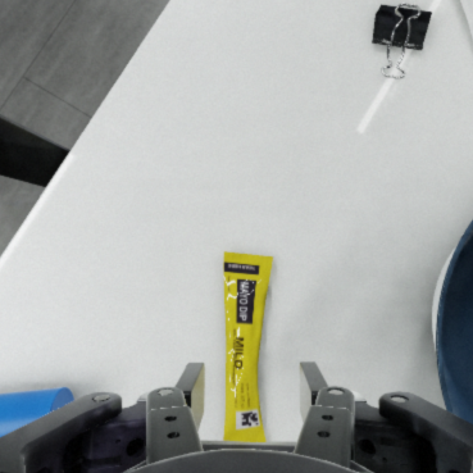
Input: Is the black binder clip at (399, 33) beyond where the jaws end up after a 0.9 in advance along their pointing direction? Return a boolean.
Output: true
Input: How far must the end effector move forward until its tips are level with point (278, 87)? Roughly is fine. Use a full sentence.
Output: Along the tool axis, point (278, 87) sits beyond the tool tip by 5 cm.
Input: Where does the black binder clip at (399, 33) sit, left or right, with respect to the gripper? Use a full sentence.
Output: To line up with the black binder clip at (399, 33), the gripper must shift right.
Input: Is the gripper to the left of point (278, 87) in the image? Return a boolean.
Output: true
